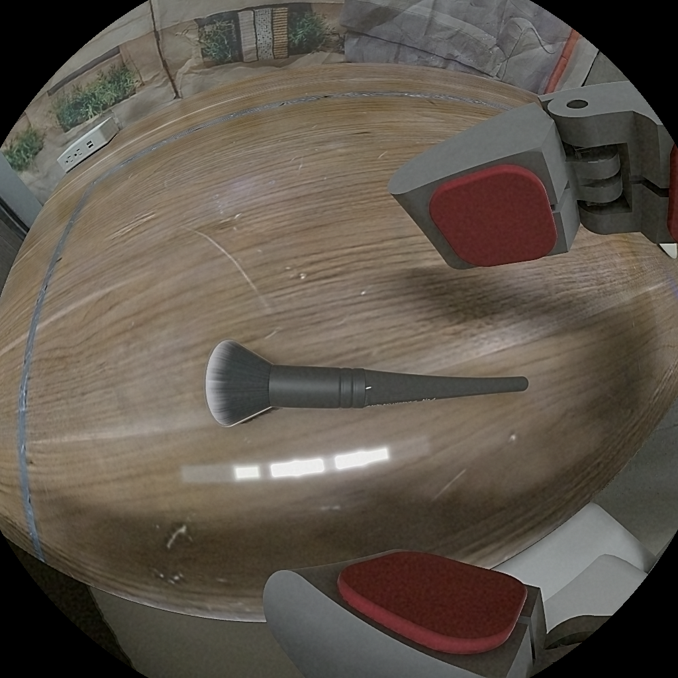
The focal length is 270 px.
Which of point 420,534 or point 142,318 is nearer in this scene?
point 420,534

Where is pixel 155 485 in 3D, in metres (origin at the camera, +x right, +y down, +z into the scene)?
(-0.094, 0.075, 0.101)

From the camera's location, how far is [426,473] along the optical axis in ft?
0.338

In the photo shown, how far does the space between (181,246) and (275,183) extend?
82 mm

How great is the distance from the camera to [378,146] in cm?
19.0

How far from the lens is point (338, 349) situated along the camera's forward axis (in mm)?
125

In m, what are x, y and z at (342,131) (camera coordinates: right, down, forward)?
(0.003, -0.199, 0.203)

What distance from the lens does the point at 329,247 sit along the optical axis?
0.147 m

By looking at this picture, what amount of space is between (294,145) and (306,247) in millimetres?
131

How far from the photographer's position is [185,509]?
9.7 cm

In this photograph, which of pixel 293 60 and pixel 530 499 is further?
pixel 293 60

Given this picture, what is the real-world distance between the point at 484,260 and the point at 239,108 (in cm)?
38.9

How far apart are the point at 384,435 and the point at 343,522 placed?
0.140ft

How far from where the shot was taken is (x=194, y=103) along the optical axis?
29.5 cm

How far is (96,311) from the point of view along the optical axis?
5.51 inches

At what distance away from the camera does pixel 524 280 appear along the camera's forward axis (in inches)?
5.42

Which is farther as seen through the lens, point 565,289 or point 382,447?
point 565,289
